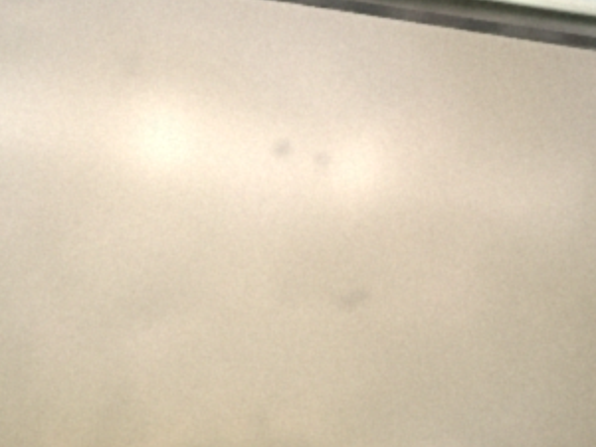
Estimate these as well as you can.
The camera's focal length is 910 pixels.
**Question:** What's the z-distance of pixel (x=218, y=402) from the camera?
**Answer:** 0.20m

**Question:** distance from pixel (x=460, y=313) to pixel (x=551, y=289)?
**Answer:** 0.02m

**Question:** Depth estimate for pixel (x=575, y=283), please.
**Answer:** 0.22m

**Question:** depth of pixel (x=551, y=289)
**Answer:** 0.22m

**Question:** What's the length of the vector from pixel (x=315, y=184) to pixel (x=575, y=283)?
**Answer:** 0.06m

